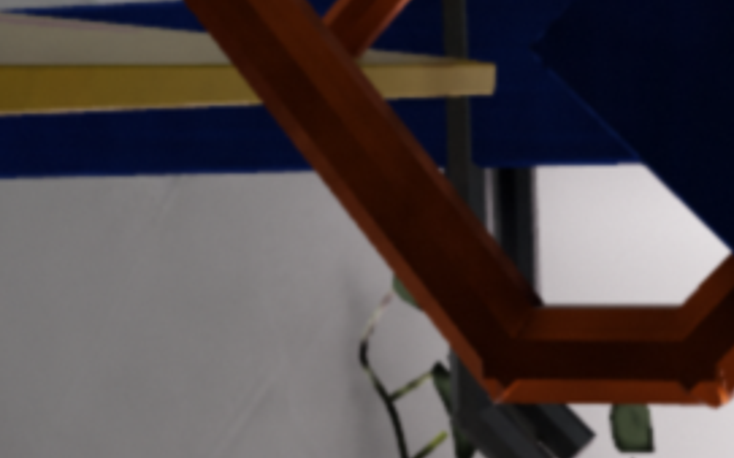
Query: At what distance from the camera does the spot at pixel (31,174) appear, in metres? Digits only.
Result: 0.34
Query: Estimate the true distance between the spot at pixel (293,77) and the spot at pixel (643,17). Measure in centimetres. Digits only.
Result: 3
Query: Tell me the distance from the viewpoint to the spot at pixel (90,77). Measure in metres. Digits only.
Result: 0.17
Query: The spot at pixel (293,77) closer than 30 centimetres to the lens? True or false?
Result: True
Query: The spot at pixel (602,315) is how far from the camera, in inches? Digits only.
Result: 5
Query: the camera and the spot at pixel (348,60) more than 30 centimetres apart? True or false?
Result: False
